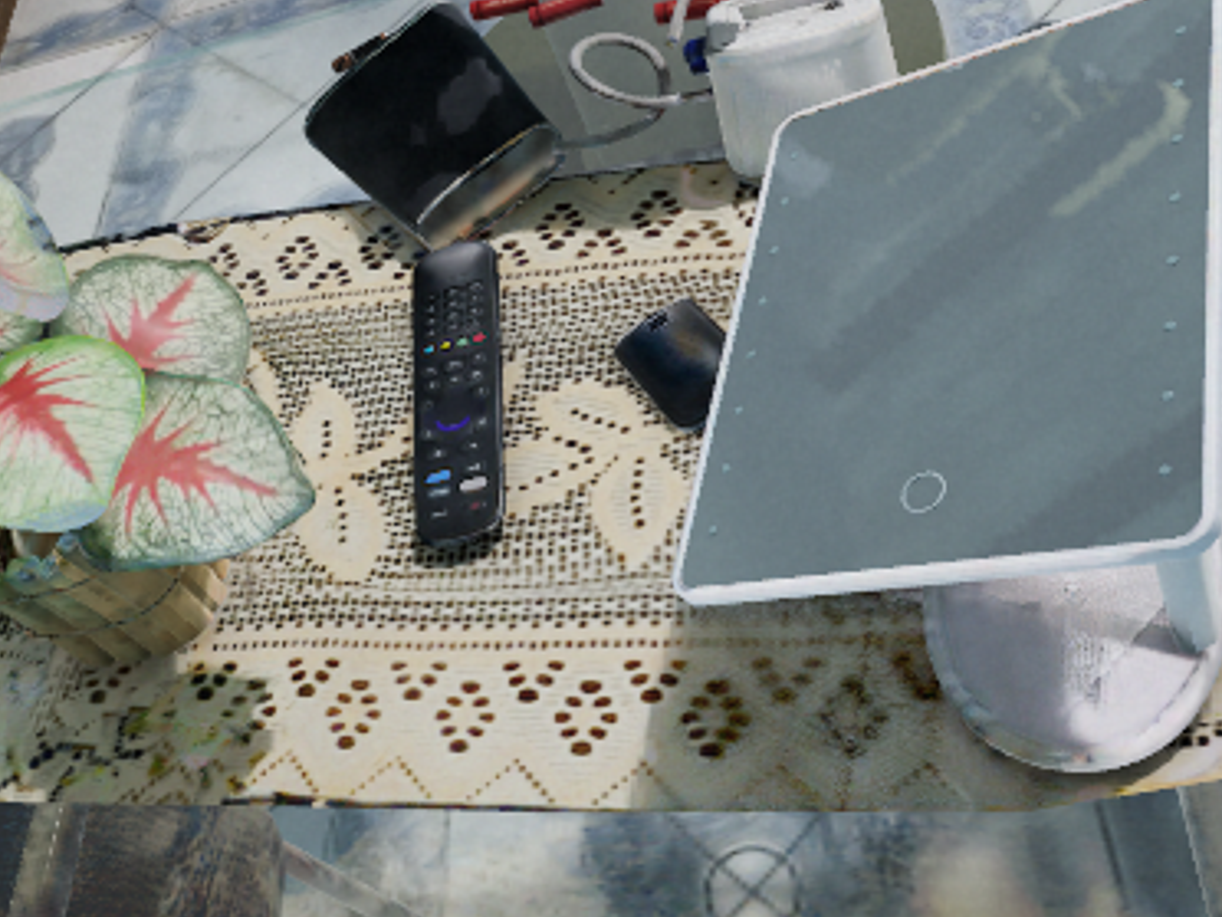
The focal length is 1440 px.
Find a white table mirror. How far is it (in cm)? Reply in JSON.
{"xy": [983, 274], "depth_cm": 46.1}
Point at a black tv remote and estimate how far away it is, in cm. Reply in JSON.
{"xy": [468, 313], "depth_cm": 79.5}
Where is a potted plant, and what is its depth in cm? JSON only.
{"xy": [146, 455], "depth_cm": 62.9}
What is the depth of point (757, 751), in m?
0.61
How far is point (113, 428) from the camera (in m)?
0.54
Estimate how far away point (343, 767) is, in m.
0.68
